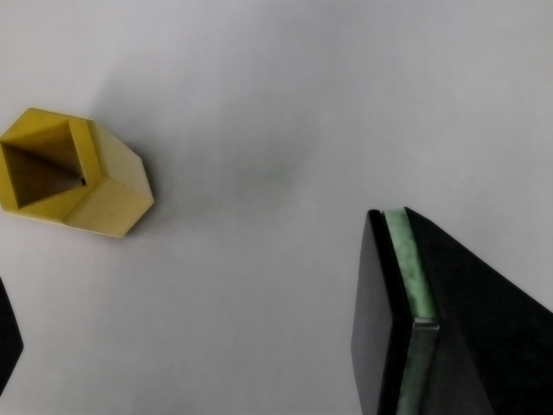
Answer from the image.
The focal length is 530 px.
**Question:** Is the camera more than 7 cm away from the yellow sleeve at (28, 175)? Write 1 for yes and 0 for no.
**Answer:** 1

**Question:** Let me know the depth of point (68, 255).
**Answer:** The depth is 16.7 cm.

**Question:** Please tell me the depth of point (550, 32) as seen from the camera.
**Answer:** That's 17.4 cm.

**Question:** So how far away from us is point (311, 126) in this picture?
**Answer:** 17.1 cm from the camera.

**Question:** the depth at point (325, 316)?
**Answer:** About 16.4 cm from the camera.

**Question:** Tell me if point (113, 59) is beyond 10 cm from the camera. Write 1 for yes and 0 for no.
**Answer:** 1

